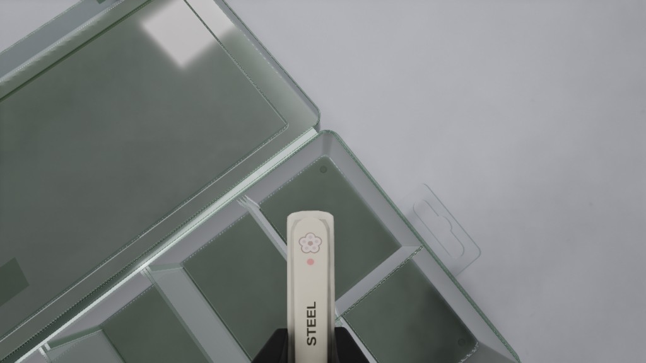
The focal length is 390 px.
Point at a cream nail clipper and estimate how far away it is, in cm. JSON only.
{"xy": [315, 311], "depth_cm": 10.5}
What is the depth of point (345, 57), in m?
0.218
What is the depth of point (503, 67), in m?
0.220
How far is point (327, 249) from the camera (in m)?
0.115
